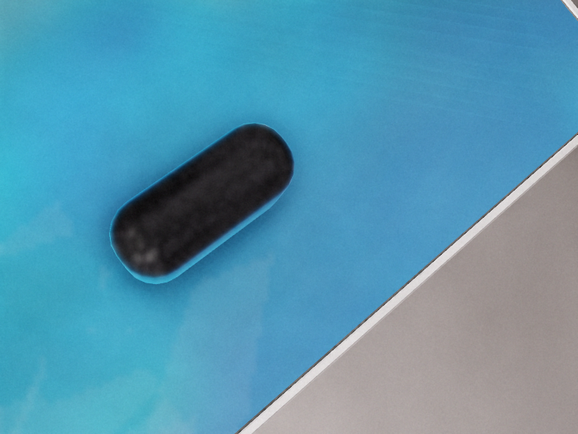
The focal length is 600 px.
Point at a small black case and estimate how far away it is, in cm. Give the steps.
Location: (199, 193)
Opposite edges: (120, 262), (285, 141)
Apparent span = sqrt((285 - 120)**2 + (262 - 141)**2) = 205 px
Physical span ~ 5.2 cm
Distance from the camera = focal length * physical span / apparent span = 600 * 5.2 / 205 = 15.2 cm
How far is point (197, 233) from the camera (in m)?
0.149
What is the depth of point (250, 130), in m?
0.156
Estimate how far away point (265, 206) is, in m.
0.162
